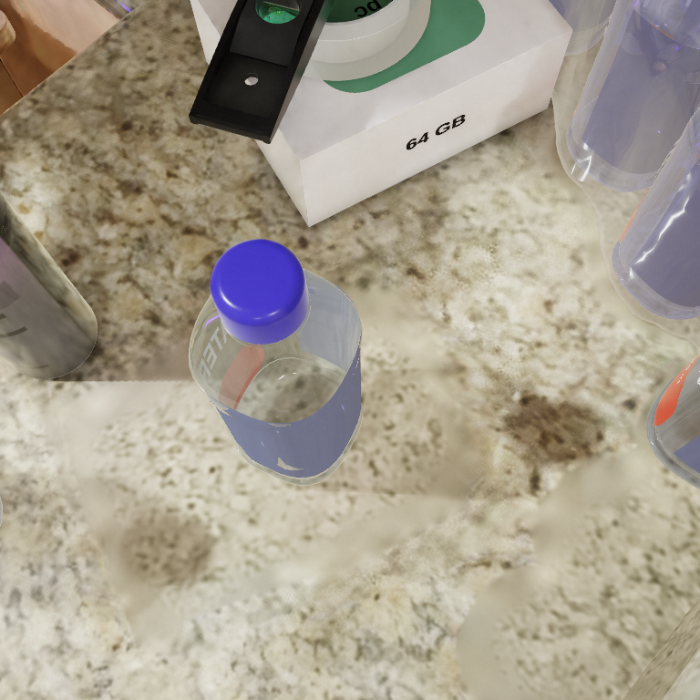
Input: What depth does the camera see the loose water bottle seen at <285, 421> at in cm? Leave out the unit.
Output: 30.1
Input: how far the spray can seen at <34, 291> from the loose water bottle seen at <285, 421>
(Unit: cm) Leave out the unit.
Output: 14.6
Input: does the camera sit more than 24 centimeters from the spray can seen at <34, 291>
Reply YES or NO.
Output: YES
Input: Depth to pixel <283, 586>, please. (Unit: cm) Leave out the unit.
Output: 40.2
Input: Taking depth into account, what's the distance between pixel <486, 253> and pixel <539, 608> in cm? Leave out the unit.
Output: 19.1
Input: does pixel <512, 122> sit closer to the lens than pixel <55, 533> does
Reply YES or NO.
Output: NO
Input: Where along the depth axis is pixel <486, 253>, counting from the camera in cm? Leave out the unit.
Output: 46.4
